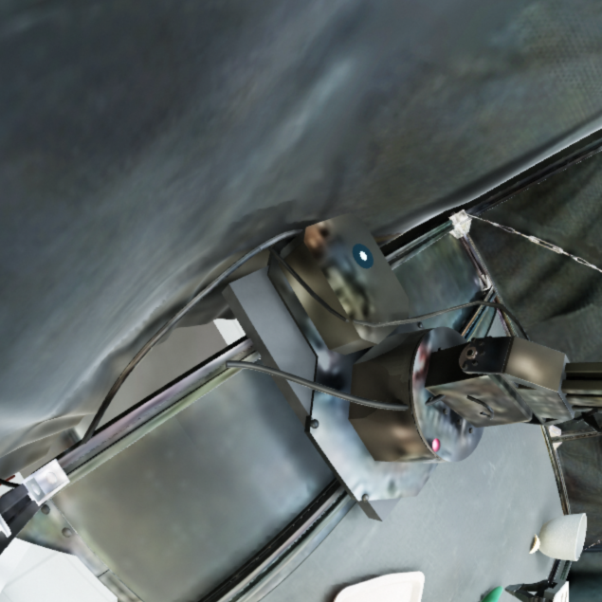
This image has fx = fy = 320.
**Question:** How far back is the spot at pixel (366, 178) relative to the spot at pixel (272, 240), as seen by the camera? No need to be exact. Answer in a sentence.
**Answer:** The front-to-back separation from the spot at pixel (272, 240) back to the spot at pixel (366, 178) is 8 cm.

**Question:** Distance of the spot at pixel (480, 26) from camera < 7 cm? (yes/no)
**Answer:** No

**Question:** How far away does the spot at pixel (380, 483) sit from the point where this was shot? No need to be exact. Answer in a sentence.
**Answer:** The scene depth at the spot at pixel (380, 483) is 27 cm.

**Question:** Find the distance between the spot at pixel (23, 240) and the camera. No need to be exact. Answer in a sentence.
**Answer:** The distance between the camera and the spot at pixel (23, 240) comes out to 7 cm.

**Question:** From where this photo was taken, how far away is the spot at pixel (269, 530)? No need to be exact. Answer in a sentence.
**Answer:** The spot at pixel (269, 530) has a depth from the camera of 24 cm.

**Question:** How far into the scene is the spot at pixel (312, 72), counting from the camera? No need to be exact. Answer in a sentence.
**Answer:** Looking through the camera, the spot at pixel (312, 72) is about 16 cm away.

